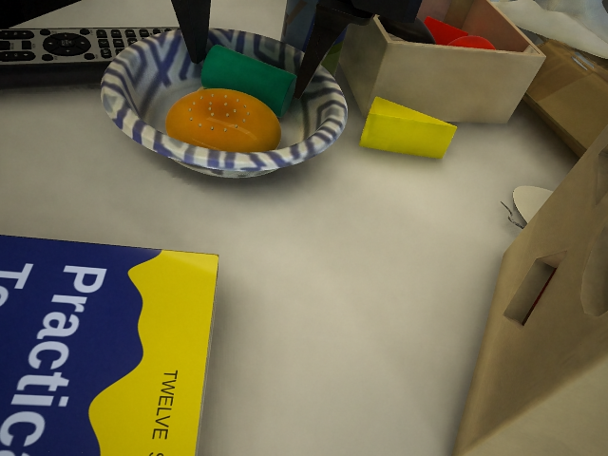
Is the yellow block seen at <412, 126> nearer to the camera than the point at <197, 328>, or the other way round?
The point at <197, 328> is closest.

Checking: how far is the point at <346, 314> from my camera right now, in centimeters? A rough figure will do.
Maybe 23 centimeters.

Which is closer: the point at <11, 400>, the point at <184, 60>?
The point at <11, 400>, it seems.

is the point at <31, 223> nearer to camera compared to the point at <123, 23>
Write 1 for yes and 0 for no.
1

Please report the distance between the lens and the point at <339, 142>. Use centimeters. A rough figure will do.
About 33 centimeters from the camera.

